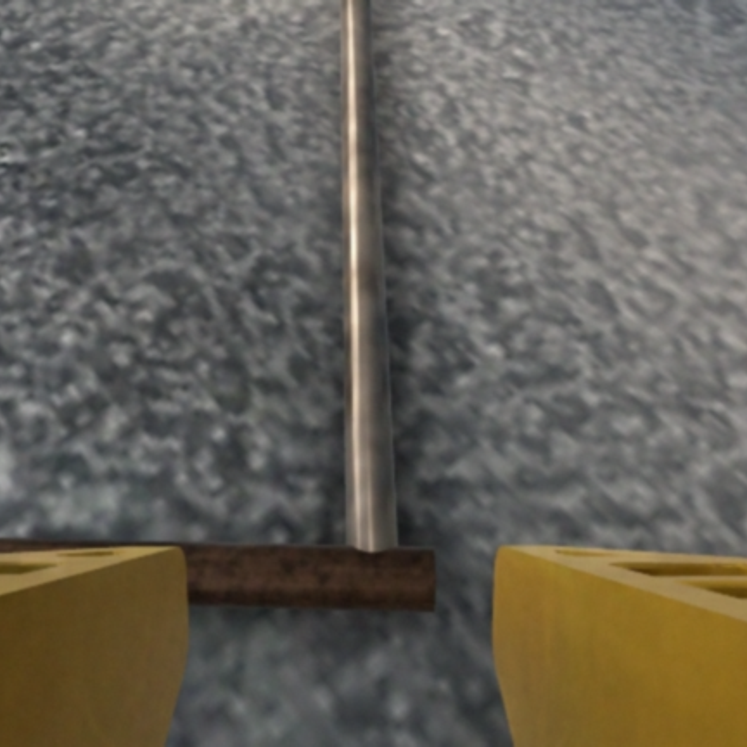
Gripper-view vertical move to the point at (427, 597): Down.
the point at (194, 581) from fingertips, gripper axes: The gripper should go 2.3 cm left, 1.5 cm down and 3.1 cm forward.
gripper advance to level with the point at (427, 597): 1 inch.
